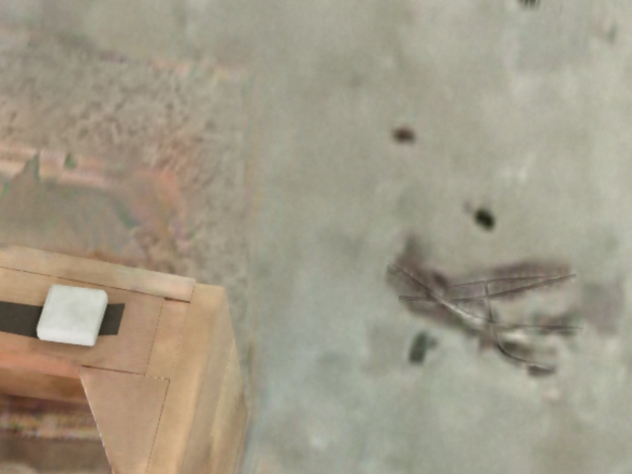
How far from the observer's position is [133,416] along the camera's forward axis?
199.6cm

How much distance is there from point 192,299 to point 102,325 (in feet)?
0.243

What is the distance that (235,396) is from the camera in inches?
84.99

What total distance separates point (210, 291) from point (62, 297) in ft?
0.381

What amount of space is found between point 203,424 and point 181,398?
0.143ft

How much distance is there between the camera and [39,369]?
204.4 centimetres

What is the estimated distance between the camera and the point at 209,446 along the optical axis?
2.070 m

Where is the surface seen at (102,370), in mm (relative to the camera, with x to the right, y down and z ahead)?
(-166, 104, 2021)

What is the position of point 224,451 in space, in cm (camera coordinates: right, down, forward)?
(-7.6, 17.7, 213.7)

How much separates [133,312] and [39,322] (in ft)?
0.246

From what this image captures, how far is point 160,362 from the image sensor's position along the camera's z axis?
6.631 ft

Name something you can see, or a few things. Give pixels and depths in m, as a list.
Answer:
- white block (90, 306): 2.038 m

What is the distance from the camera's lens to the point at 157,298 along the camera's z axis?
205.4cm

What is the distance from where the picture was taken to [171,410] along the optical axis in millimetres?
1997

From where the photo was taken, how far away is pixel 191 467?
2.010 metres
